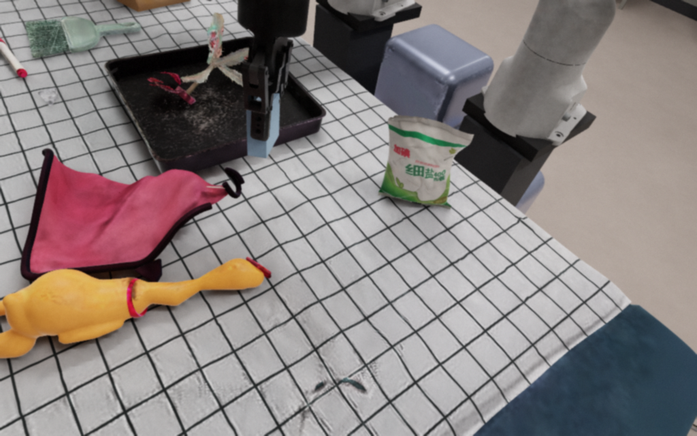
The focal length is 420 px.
What's the depth of the green hand brush @ (84, 35) in this frame in centimetres?

79.0 cm

Tell me if the orange rubber chicken @ (48, 310) is nearer to the camera than 70 cm. True or false?

True

hey which is further back, the spot at pixel (157, 75) or the white bag @ (426, 150)

The spot at pixel (157, 75)

Give me the depth of the pink cloth @ (90, 231). Use centimetres.

51.3 cm

Estimate the distance from the camera to the spot at pixel (455, 127). Use centimetres.

101.2 cm

What's the range from the camera to the spot at pixel (514, 190) in centimetres?

87.4 cm

